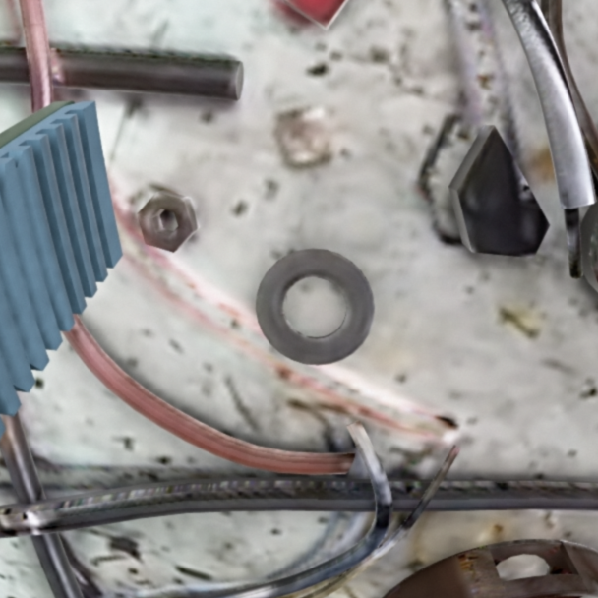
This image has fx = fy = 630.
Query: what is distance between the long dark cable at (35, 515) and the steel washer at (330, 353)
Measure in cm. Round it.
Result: 9 cm
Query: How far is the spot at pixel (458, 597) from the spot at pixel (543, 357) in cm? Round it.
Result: 7 cm
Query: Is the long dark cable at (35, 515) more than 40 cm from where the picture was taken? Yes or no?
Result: no
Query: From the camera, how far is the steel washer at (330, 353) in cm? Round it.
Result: 16 cm
